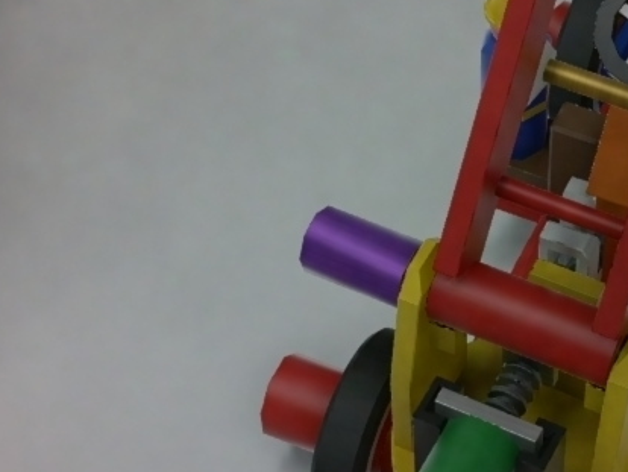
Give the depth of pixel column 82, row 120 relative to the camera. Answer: 59.7 cm
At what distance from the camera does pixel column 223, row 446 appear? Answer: 52.3 cm
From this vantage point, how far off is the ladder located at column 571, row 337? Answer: 41.4 cm
